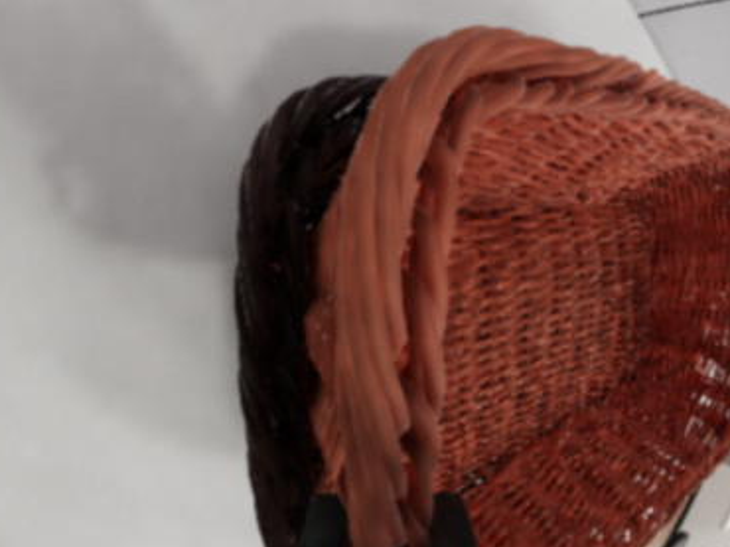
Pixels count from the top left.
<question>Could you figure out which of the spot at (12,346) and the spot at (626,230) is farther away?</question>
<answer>the spot at (626,230)</answer>
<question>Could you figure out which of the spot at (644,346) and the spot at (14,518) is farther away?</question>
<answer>the spot at (644,346)</answer>
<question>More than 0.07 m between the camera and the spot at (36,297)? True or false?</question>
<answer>true</answer>
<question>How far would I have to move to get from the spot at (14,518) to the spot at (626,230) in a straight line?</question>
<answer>0.359 m</answer>
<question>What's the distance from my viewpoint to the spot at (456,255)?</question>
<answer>0.171 m</answer>
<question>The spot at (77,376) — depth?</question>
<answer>0.169 m</answer>
